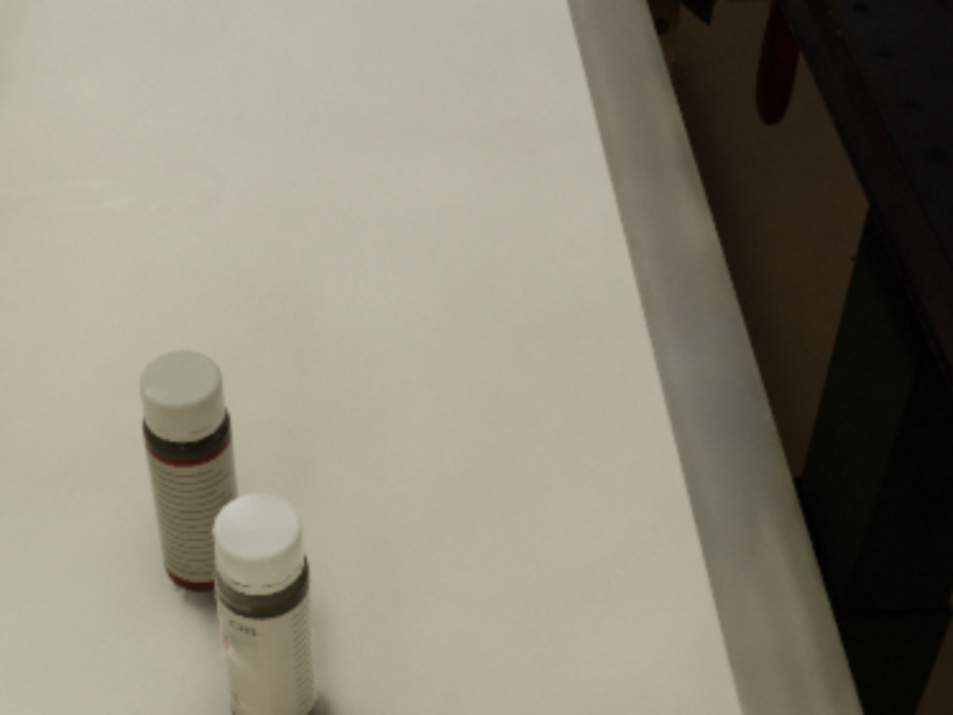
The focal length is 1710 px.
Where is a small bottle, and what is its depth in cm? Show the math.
Position in the image: (261, 680)
Endpoints: (222, 653), (314, 645)
Apparent size = √((314 - 222)² + (653 - 645)²) = 92 px
Physical size ≈ 2.4 cm
Distance from the camera = focal length × physical size / apparent size = 1710 × 2.4 / 92 = 44.6 cm
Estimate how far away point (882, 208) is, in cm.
59.7
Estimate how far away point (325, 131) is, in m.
0.656
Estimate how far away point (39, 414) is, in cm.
55.2
